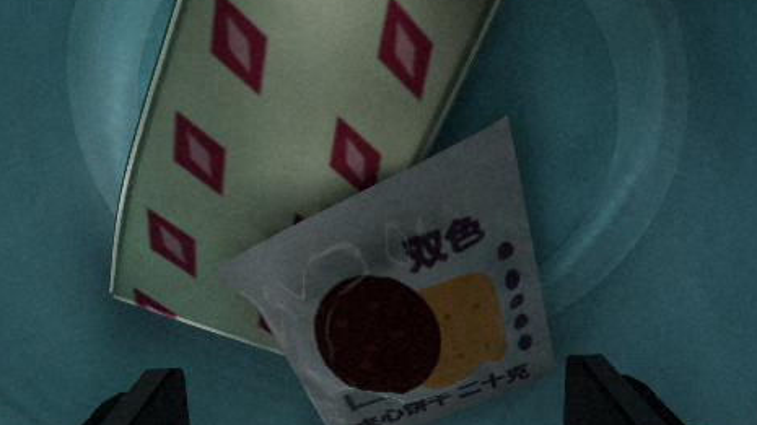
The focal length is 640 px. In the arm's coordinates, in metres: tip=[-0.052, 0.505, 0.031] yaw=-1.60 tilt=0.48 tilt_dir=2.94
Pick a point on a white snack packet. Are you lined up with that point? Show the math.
White snack packet: at (424, 316)
Where the gripper would land: (385, 299)
Offset right in the picture ≈ 0.011 m
Offset up in the picture ≈ -0.009 m
Picture right, in the arm's axes = (cos(yaw), sin(yaw)) = (cos(-1.60), sin(-1.60)) = (-0.029, -1.000)
Picture up, in the arm's axes = (-sin(yaw), cos(yaw)) = (1.000, -0.029)
Move = offset right × picture right + offset up × picture up = 0.011 × (-0.029, -1.000) + (-0.009) × (1.000, -0.029) = (-0.009, -0.011) m
Goal = tip + move = (-0.052, 0.505) + (-0.009, -0.011) = (-0.061, 0.494) m
Length of the move = √((-0.009)² + (-0.011)²) = 0.014 m
Lined up (within 0.02 m)? 0.014 < 0.02, so yes
